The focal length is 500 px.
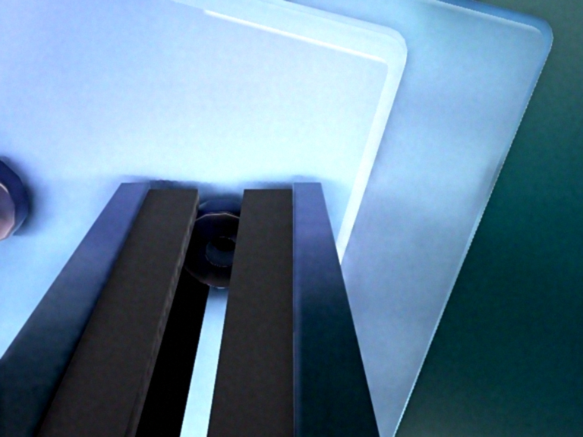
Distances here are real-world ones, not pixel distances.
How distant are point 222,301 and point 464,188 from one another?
47 mm

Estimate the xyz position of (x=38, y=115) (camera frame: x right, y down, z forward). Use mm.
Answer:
(-39, -16, 76)

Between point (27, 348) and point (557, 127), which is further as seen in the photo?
point (557, 127)

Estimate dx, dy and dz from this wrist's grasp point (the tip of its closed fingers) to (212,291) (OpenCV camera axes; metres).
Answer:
(-0.003, 0.008, 0.009)

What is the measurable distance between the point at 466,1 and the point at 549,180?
3.5 cm

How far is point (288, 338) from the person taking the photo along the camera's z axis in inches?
2.04

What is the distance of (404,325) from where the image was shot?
0.10 m

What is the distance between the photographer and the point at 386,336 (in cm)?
10.1

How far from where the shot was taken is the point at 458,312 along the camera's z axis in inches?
3.93

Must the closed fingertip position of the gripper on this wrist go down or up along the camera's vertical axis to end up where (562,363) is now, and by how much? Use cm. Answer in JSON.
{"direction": "down", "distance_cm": 2.6}

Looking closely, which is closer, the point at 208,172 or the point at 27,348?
the point at 27,348

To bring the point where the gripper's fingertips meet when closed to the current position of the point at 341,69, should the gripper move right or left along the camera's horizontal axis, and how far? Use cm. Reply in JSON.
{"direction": "right", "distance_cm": 1.8}

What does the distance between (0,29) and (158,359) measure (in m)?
0.05

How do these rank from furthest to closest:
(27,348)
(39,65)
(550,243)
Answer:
(550,243) > (39,65) > (27,348)

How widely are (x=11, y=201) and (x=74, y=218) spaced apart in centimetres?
1.0

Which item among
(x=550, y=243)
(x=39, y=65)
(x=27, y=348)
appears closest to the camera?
(x=27, y=348)

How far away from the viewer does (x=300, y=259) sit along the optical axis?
61 mm

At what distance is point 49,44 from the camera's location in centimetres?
7.1

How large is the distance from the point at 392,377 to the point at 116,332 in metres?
0.07

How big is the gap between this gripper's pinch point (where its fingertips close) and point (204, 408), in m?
0.04

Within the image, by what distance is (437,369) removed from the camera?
10.6cm

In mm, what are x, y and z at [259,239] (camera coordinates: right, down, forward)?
(-4, 3, 66)

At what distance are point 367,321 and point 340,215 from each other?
27 millimetres

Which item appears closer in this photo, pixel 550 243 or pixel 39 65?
pixel 39 65

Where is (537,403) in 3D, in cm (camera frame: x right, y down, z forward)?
(5.4, 4.1, 11.1)

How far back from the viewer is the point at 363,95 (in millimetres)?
75

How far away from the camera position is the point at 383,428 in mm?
112
